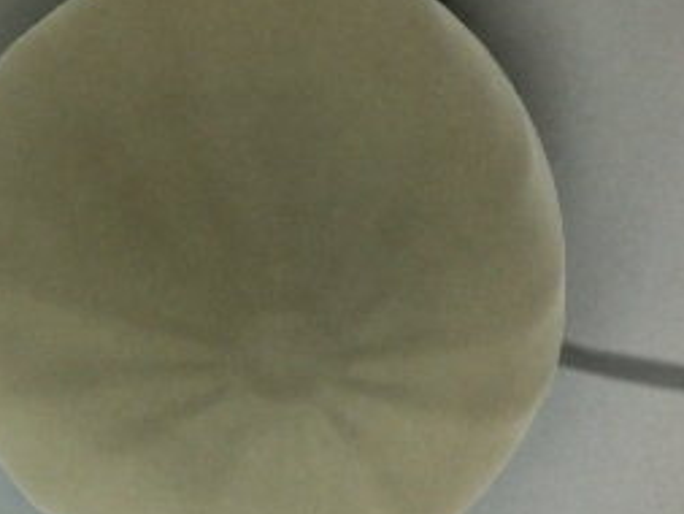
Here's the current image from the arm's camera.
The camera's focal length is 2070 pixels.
1. Depth ordering question: the spot at pixel column 431, row 282 in front of the spot at pixel column 674, row 33 relative to the camera?
A. Yes B. No
A
2. Find the distance between the bun at column 231, row 223 and the spot at pixel column 187, row 58. In mm, please.
13 millimeters.
3. Checking: how far is the spot at pixel column 287, row 136 from the spot at pixel column 125, row 104 in mm?
12 millimeters.
4. Compute the depth of the bun at column 231, row 223 in camera coordinates.
A. 55 millimeters B. 88 millimeters C. 141 millimeters D. 34 millimeters
C
5. How far does the spot at pixel column 187, row 58 lie from the point of view of this shot?
A. 220 millimeters B. 145 millimeters
B
